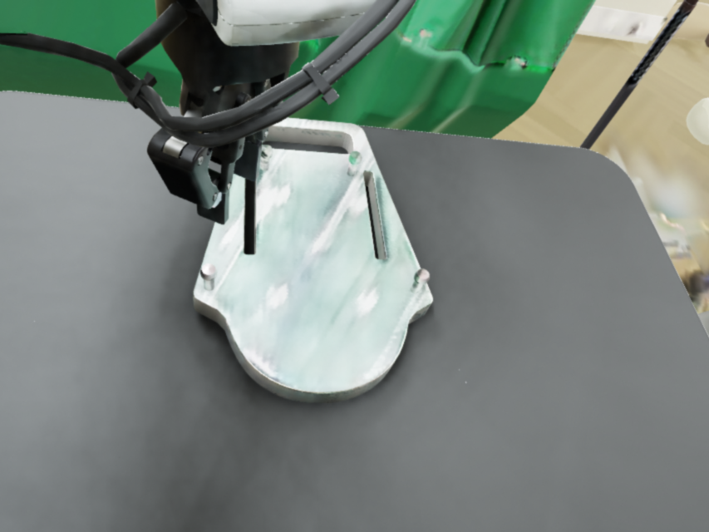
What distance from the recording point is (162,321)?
15.93 inches

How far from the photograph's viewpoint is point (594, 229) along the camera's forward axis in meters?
0.56

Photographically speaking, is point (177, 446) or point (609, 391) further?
point (609, 391)

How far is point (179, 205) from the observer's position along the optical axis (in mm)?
468

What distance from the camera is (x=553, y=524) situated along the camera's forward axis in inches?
14.90

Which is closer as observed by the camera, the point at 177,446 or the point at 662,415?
the point at 177,446

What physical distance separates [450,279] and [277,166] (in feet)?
0.61

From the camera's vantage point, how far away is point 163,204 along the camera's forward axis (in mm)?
465

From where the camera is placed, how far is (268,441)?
1.217ft

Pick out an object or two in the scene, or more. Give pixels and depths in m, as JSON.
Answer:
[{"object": "pale green board", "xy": [329, 278], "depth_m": 0.431}]

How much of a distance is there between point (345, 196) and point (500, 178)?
0.19m

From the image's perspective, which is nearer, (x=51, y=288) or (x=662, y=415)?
(x=51, y=288)

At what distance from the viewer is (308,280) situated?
0.43m

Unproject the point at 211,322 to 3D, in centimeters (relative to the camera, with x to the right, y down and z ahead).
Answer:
(-10.9, 4.3, 41.2)

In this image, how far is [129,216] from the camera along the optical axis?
1.480 ft

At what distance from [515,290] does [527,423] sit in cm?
12.3

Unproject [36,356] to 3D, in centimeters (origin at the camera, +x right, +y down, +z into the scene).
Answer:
(-21.9, 6.2, 37.2)

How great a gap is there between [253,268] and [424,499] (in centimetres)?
20.9
